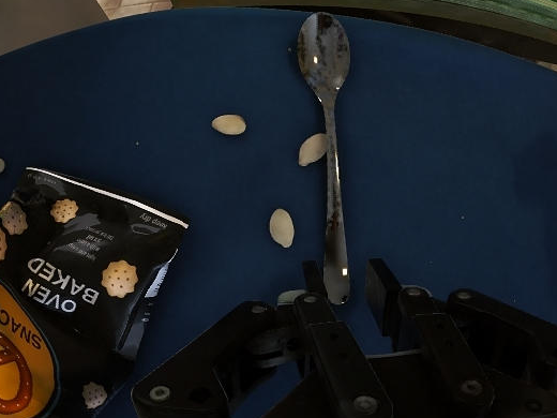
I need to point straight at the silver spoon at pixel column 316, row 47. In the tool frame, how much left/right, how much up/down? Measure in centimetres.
Shift 0.6 centimetres left and 12.2 centimetres up.

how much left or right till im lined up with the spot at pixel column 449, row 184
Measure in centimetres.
Maybe 7.2 centimetres right.

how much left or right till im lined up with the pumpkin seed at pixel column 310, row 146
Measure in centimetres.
Maybe 1.3 centimetres left.

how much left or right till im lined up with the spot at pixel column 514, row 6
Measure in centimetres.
Maybe 25.8 centimetres right.

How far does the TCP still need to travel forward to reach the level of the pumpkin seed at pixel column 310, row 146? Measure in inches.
Something like 1.7 inches.

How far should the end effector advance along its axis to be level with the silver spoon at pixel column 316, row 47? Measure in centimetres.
Looks like 7.0 centimetres.

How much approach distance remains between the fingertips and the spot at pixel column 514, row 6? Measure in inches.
It's 8.2 inches.

